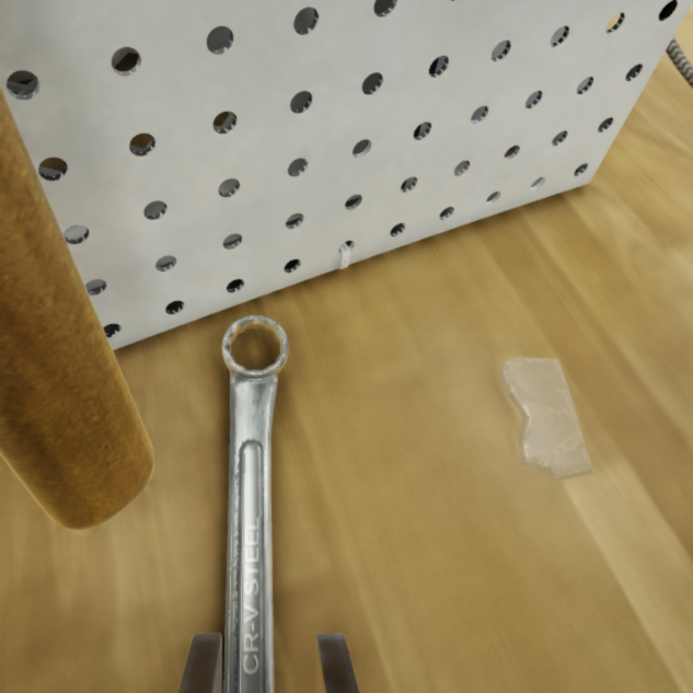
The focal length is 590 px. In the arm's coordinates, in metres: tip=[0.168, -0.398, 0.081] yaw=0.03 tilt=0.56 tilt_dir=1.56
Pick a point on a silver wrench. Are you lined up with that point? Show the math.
Silver wrench: at (255, 459)
Where the gripper would land: (267, 680)
Offset right in the picture: about -0.005 m
Offset up in the picture: about 0.063 m
Picture right, in the arm's axes = (cos(yaw), sin(yaw)) = (cos(0.03), sin(0.03)) = (1.000, 0.030)
Picture up, in the arm's axes = (-sin(yaw), cos(yaw)) = (-0.030, 1.000)
Move = offset right * picture right + offset up * picture up = -0.005 * (1.000, 0.030) + 0.063 * (-0.030, 1.000) = (-0.007, 0.063) m
Goal = tip + move = (0.168, -0.398) + (-0.007, 0.063) = (0.161, -0.335) m
Distance to move = sqrt((-0.007)^2 + 0.063^2) = 0.063 m
Lined up (within 0.02 m)? 0.063 >= 0.02, so no
